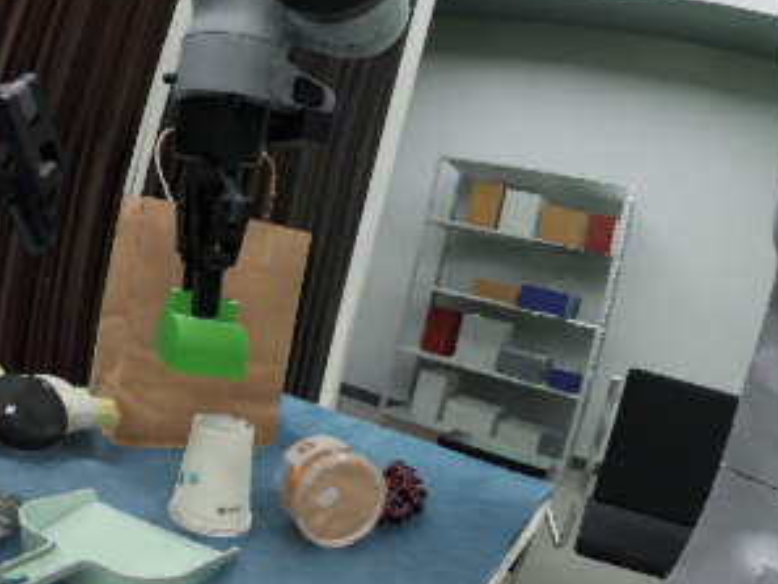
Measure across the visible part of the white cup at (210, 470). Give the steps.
Actual size ≈ 5.8 cm
Endpoints: (180, 470), (251, 472)
Apparent size = √((251 − 180)² + (472 − 470)²) = 71 px
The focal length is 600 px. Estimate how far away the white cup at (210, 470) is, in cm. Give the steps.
Depth = focal length × actual size ÷ apparent size = 600 × 5.8 ÷ 71 = 49.0 cm
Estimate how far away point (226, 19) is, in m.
0.392
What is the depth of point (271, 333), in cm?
67.8
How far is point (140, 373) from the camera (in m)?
0.589
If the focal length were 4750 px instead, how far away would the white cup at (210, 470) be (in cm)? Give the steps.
Depth = focal length × actual size ÷ apparent size = 4750 × 5.8 ÷ 71 = 388.0 cm
